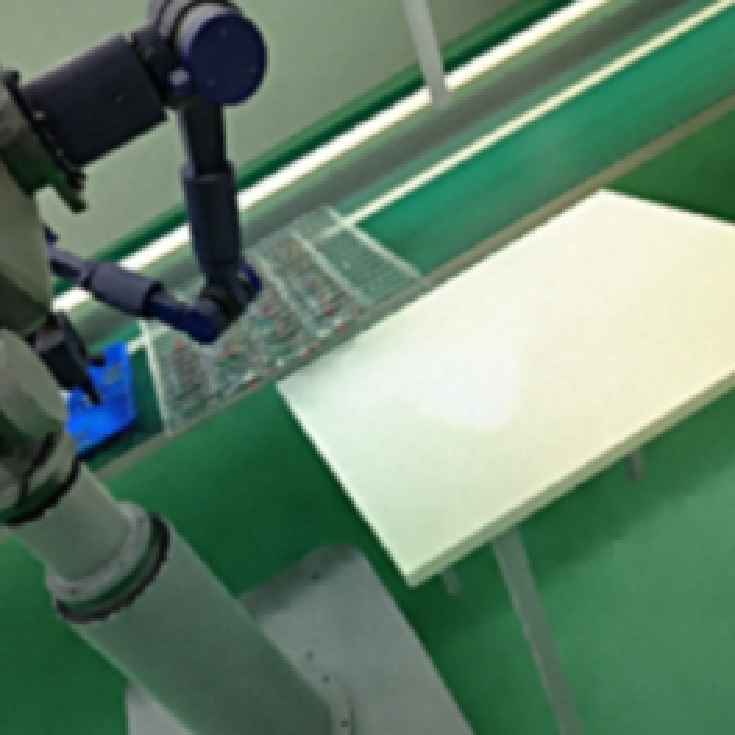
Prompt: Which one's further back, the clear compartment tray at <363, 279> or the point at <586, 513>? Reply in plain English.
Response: For the clear compartment tray at <363, 279> versus the point at <586, 513>, the deeper object is the point at <586, 513>.

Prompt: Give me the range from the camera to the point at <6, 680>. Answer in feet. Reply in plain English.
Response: The estimated depth of the point at <6, 680> from the camera is 5.6 feet.

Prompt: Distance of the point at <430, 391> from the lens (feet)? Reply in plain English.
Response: The z-distance from the camera to the point at <430, 391> is 3.0 feet.

